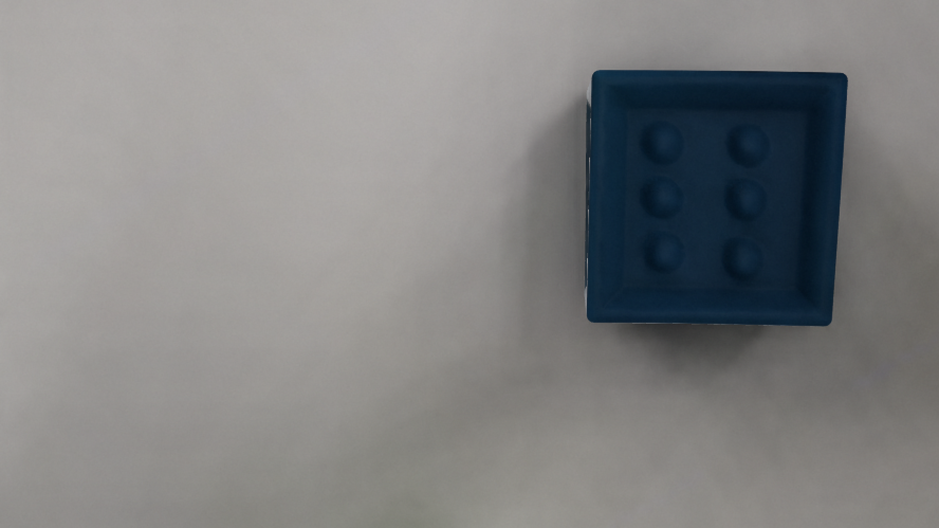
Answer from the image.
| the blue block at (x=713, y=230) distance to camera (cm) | 28 |
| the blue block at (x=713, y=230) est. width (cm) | 5 |
